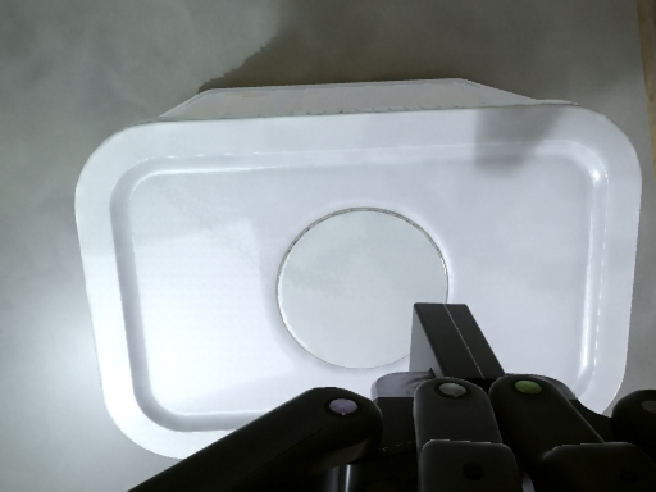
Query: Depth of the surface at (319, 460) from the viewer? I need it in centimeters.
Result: 10.8 cm
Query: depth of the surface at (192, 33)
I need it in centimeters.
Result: 35.6 cm
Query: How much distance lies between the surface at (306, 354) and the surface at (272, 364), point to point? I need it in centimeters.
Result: 1.1 cm
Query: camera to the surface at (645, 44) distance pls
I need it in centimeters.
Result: 36.4 cm
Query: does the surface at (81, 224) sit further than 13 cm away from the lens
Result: Yes
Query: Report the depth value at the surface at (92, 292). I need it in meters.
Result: 0.222 m
